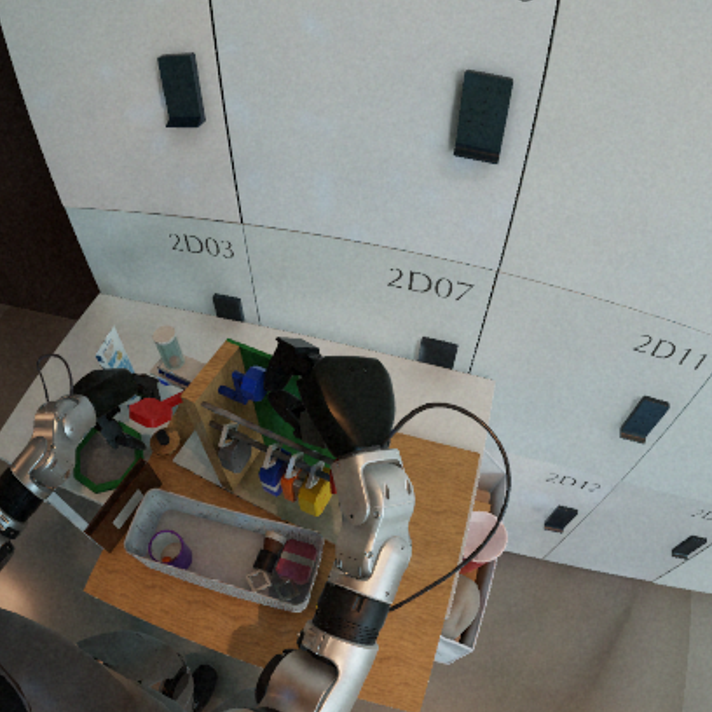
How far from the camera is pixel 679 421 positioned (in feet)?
2.510

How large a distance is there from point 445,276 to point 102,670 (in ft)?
2.070

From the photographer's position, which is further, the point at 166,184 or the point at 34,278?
the point at 34,278

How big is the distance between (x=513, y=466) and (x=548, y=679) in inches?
26.71

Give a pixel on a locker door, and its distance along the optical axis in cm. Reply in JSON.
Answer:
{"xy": [147, 150], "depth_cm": 67.9}

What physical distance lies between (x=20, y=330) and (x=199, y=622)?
197.8cm

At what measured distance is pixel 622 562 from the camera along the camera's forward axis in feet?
4.017

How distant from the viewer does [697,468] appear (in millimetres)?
836

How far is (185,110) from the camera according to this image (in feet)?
1.978

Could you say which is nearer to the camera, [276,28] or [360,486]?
[360,486]

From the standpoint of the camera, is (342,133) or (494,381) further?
(494,381)

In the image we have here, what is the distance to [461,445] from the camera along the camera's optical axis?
2.451 ft

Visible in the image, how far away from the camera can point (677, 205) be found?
51.1 centimetres

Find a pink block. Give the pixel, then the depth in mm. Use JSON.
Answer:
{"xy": [295, 554], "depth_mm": 604}

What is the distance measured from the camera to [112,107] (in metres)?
0.629

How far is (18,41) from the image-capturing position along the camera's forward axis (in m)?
0.555

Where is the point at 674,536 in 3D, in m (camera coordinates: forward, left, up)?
(1.047, -0.803, -0.431)

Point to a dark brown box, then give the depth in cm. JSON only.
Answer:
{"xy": [103, 533], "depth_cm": 58.7}

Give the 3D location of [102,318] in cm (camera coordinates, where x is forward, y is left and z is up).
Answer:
(92.1, 49.9, 8.3)

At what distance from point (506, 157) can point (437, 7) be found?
0.192 meters

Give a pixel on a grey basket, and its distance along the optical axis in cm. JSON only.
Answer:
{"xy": [219, 569], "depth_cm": 60.6}
